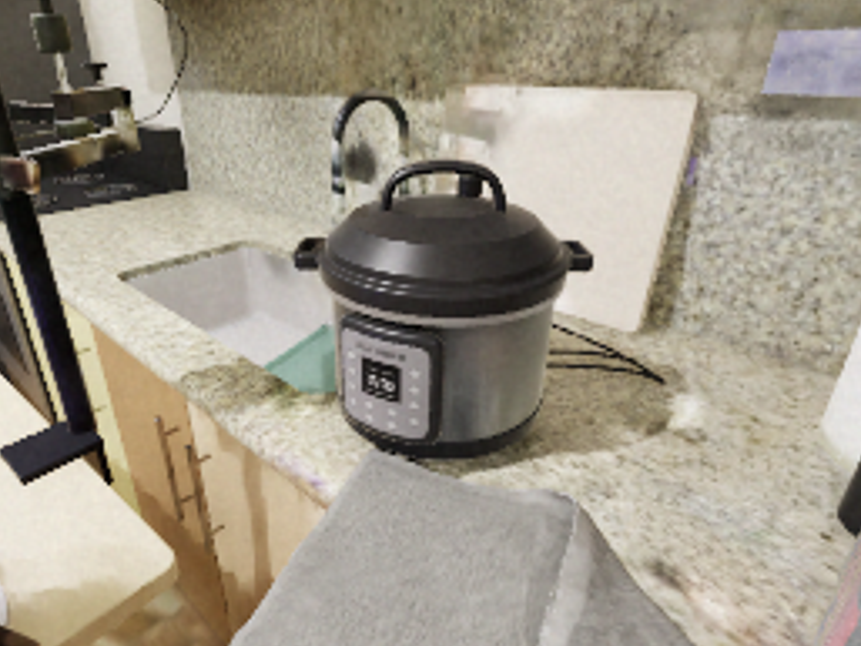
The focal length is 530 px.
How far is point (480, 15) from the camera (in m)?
0.93
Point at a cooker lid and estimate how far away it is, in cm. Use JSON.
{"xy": [396, 246], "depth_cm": 49.8}
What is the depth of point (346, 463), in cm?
57.9
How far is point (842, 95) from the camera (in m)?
0.64
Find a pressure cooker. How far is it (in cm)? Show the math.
Location: (400, 410)
Endpoints: (335, 379), (542, 382)
Size in pixels = √((542 − 335)² + (382 − 379)²) = 207 px
True size ≈ 22.3 cm
Depth = focal length × true size / size in pixels = 530 × 22.3 / 207 = 57.1 cm
